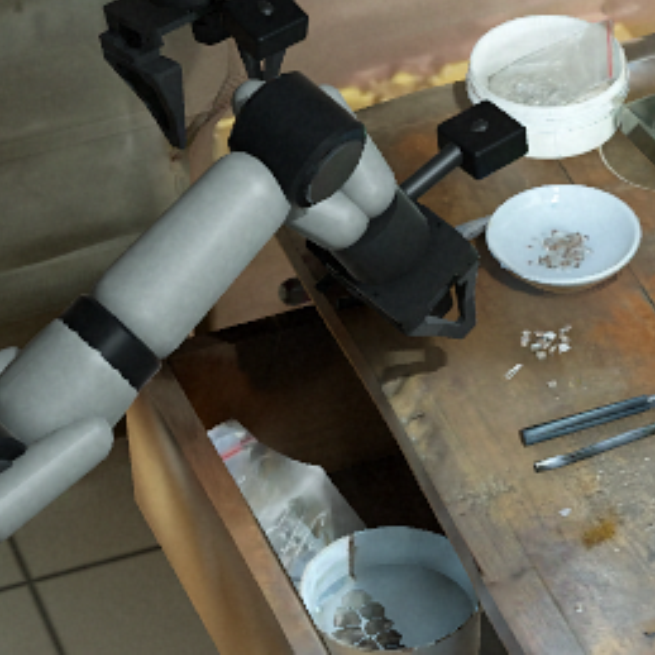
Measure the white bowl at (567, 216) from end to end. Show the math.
Physical size ≈ 10.0 cm
Endpoints: (485, 238), (639, 238)
Size in the image = 639 − 485 = 154 px
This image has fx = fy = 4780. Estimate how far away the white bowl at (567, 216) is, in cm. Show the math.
Distance from the camera = focal length × physical size / size in the image = 4780 × 10.0 / 154 = 310.4 cm
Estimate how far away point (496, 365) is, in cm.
304.4
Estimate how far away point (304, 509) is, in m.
3.147
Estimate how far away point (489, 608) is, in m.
2.885
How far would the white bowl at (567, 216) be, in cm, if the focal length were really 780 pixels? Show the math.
Distance from the camera = focal length × physical size / size in the image = 780 × 10.0 / 154 = 50.6 cm
